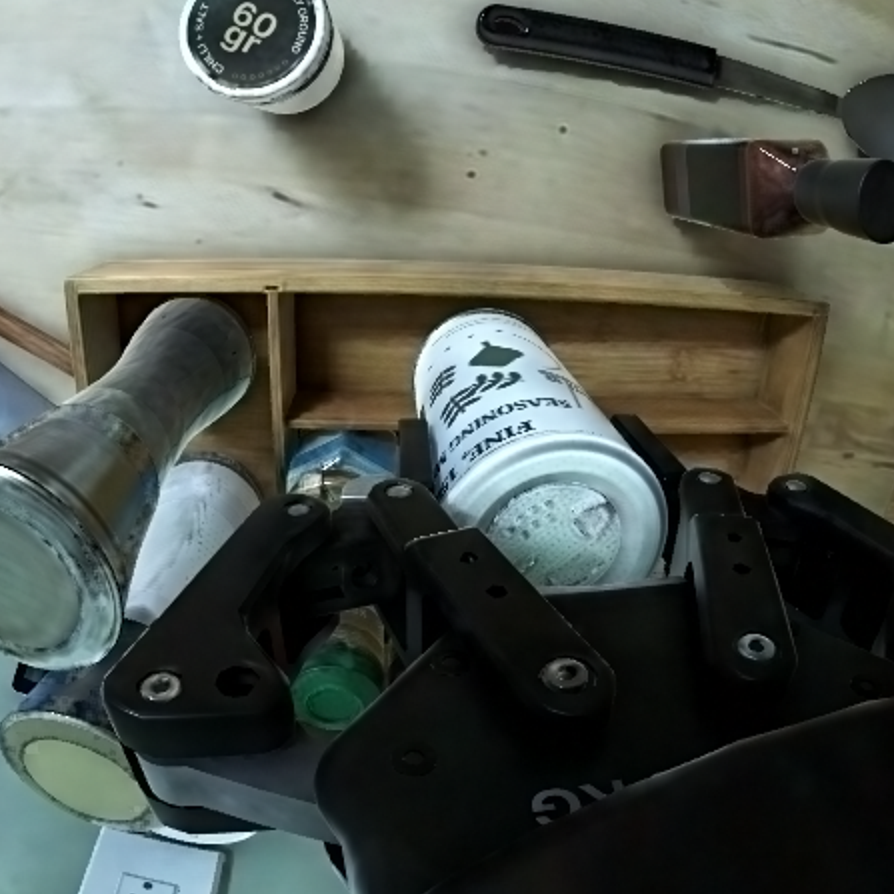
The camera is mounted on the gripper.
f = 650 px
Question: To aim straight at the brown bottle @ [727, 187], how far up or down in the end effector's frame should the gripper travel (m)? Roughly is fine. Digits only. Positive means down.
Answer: -0.07

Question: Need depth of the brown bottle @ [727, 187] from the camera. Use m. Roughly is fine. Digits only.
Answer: 0.23

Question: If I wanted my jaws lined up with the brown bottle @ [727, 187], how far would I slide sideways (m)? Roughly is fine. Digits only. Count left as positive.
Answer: -0.10

